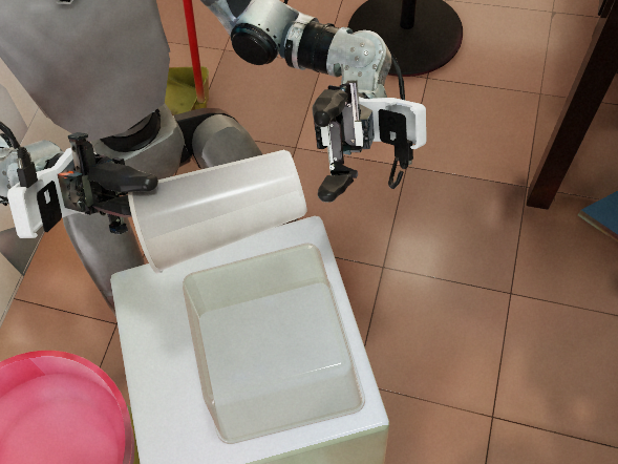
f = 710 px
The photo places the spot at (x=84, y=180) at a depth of 64.7 cm.
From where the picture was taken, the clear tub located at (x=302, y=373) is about 71.8 cm away.
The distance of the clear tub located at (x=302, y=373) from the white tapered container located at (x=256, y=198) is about 19.7 cm.
